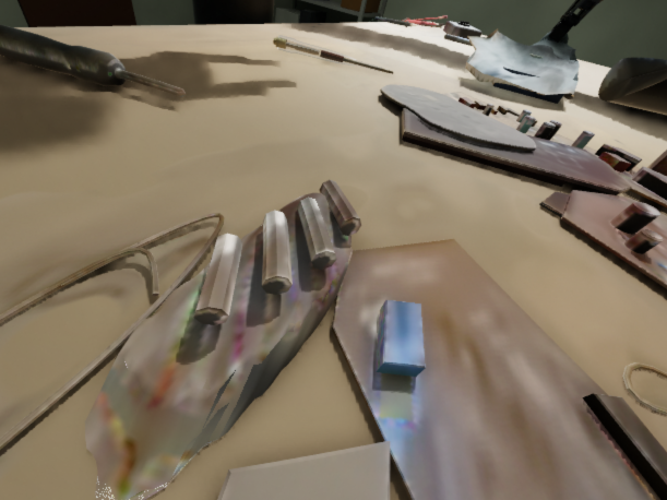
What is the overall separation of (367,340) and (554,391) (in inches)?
2.07

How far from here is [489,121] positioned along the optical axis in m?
0.240

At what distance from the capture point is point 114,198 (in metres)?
0.101

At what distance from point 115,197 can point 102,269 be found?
3.7cm

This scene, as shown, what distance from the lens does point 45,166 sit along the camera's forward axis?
104 millimetres

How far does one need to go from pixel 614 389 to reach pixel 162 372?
12.7cm

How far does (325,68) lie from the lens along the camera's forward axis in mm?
299

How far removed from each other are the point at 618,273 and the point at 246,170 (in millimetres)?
174

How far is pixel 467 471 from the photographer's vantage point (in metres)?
0.066

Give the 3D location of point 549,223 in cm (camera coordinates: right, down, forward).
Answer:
(10.9, -1.4, 16.0)

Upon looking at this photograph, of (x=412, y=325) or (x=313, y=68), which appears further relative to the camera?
(x=313, y=68)

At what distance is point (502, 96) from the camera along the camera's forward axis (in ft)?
1.166

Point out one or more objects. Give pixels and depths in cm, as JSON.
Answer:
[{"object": "grey cloth", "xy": [502, 52], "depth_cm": 38.9}, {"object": "reddish circuit board", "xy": [647, 250], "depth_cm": 14.7}, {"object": "black handled screwdriver", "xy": [84, 64], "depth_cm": 15.4}]

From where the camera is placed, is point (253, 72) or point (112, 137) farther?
point (253, 72)

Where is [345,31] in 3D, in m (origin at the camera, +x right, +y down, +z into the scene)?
(0.015, -0.390, 0.507)

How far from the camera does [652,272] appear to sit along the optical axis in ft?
0.454

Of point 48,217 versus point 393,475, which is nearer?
point 393,475

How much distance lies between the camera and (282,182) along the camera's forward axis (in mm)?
133
